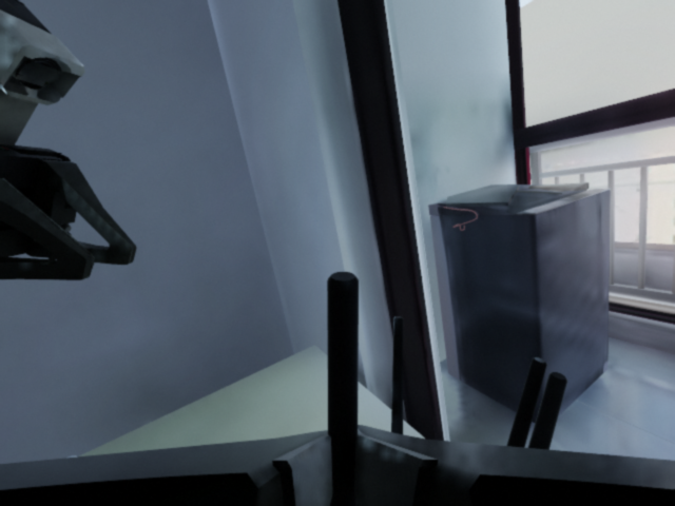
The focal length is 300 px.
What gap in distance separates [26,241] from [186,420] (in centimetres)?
41.2

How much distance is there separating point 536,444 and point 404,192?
1.752 ft

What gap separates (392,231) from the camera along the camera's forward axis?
633mm

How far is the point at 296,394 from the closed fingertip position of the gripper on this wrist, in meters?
0.48

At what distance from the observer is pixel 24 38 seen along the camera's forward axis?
140 mm

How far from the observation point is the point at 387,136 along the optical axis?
1.871 ft

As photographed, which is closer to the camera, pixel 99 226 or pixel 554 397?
pixel 554 397

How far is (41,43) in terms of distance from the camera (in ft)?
0.48

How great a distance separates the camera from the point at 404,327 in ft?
2.26

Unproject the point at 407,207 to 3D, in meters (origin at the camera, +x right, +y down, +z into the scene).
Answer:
(0.141, -0.092, 0.597)

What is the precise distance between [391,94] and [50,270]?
55.8cm

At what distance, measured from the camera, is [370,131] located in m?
0.61

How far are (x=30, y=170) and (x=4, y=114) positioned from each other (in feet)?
0.10

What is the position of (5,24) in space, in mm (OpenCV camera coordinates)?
(-153, -105, 137)

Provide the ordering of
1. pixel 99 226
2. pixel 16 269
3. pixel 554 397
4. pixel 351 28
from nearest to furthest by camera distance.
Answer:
pixel 554 397 < pixel 16 269 < pixel 99 226 < pixel 351 28

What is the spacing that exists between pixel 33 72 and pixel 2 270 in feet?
0.36

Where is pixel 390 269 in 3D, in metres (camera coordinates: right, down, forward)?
(0.121, 0.037, 0.675)

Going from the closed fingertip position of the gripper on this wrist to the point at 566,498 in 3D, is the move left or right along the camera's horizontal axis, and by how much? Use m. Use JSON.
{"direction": "right", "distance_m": 0.018}

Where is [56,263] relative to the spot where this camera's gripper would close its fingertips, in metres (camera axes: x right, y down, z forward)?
(-0.152, -0.042, 0.091)

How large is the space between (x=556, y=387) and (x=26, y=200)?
24.8 centimetres

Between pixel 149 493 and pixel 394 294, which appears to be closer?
pixel 149 493

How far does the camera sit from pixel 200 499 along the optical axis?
31 mm

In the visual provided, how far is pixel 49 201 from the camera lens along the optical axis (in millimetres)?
192

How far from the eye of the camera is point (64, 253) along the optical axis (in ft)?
0.52

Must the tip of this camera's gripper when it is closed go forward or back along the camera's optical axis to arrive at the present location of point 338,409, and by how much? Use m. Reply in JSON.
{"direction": "back", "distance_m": 0.023}

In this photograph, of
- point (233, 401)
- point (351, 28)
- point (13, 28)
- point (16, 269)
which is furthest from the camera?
point (351, 28)

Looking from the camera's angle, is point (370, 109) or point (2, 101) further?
point (370, 109)
